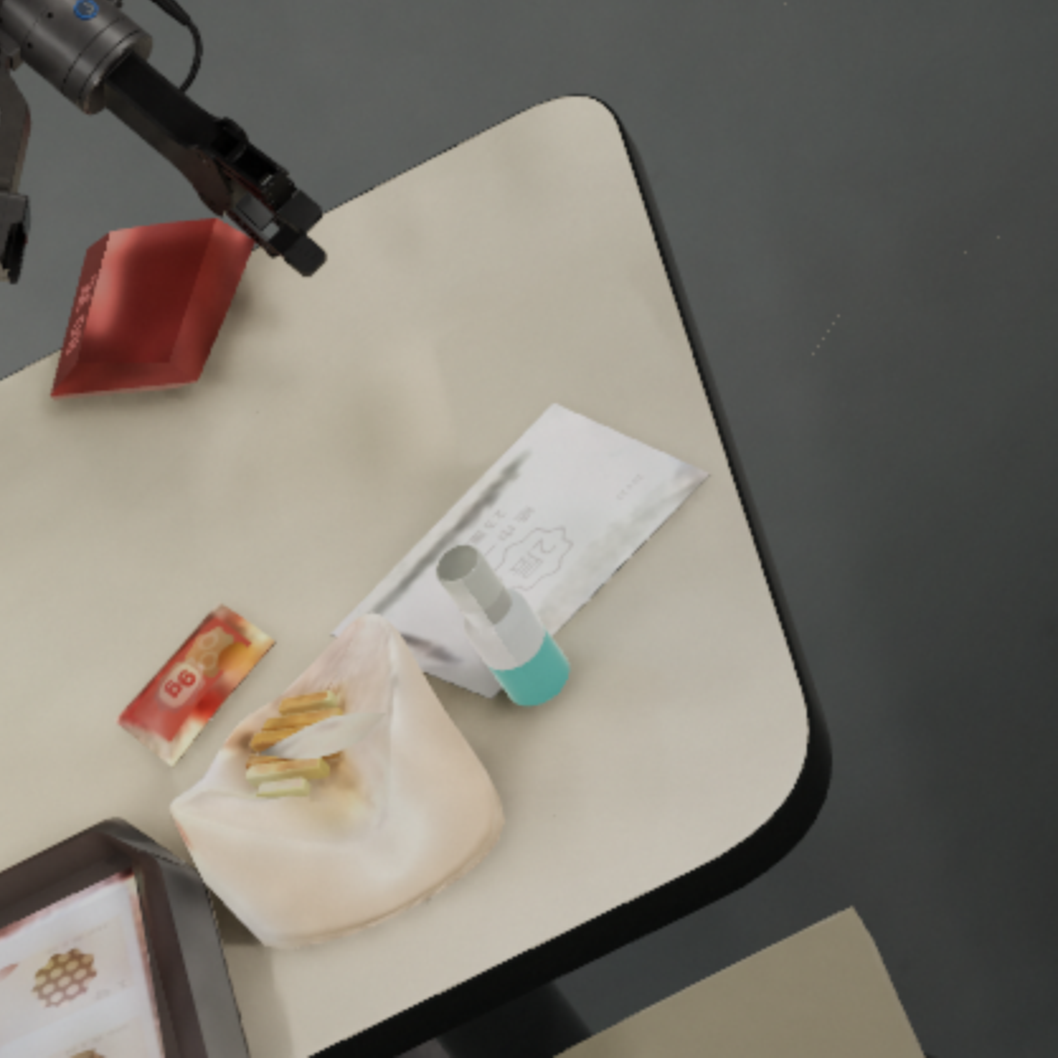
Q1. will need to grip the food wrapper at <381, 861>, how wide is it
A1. 0.15 m.

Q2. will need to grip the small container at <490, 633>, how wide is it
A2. 0.04 m.

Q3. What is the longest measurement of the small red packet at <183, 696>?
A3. 0.09 m.

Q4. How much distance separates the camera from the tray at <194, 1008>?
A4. 3.15 m.

